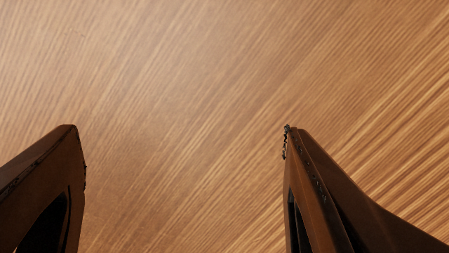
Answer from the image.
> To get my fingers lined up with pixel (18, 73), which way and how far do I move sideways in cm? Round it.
left: 10 centimetres
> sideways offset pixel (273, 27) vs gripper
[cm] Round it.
right: 3 centimetres
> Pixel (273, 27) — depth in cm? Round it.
24 centimetres
